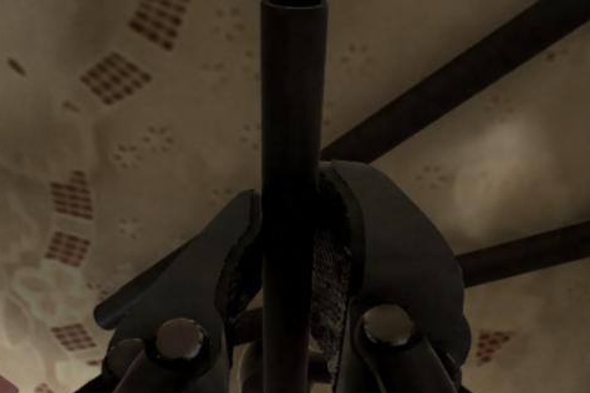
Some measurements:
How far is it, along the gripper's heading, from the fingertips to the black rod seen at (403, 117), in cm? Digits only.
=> 4.3
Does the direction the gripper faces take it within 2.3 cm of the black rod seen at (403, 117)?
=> No.
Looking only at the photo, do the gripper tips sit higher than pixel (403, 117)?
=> No.
